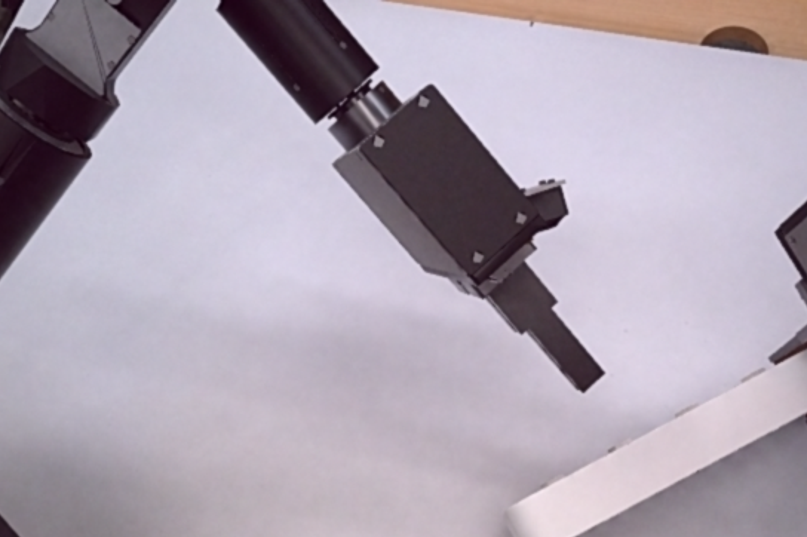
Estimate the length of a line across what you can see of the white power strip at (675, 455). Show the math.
Real size ≈ 3.0 cm
Opposite edges: (660, 426), (687, 477)
Size in pixels = √((687 - 660)² + (477 - 426)²) = 58 px
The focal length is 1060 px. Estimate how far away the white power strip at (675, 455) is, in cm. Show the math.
Distance = focal length × real size / size in pixels = 1060 × 3.0 / 58 = 54.8 cm
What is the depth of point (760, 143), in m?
0.716
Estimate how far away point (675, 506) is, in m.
0.623
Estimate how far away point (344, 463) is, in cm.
66.0
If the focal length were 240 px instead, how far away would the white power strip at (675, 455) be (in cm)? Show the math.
Distance = focal length × real size / size in pixels = 240 × 3.0 / 58 = 12.4 cm
